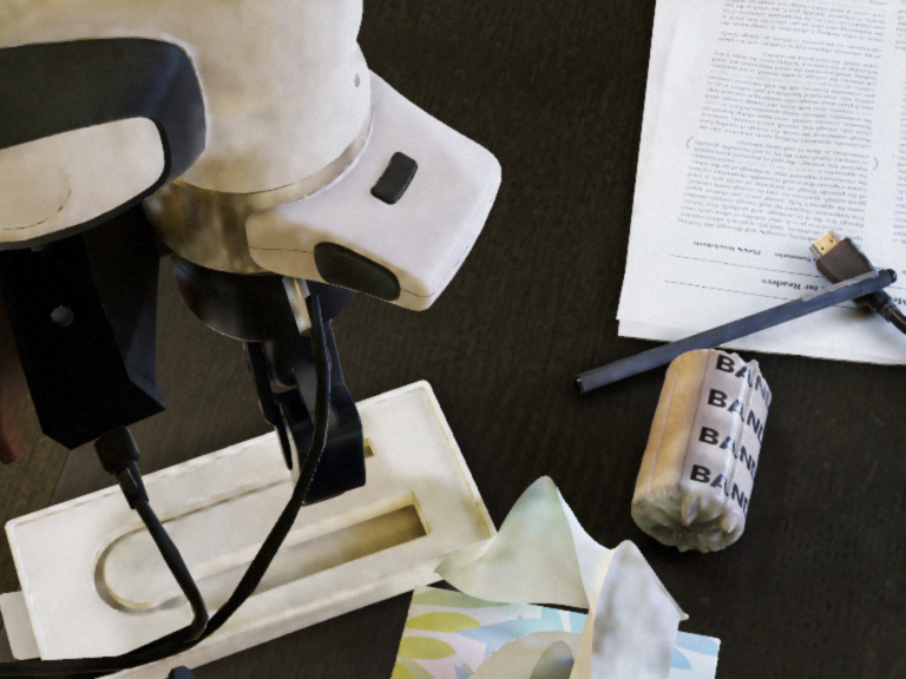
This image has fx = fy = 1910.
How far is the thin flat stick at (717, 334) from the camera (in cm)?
88.8
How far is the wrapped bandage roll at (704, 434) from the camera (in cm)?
84.3
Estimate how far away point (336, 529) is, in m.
0.86
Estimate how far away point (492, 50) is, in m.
1.02
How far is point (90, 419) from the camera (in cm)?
66.5
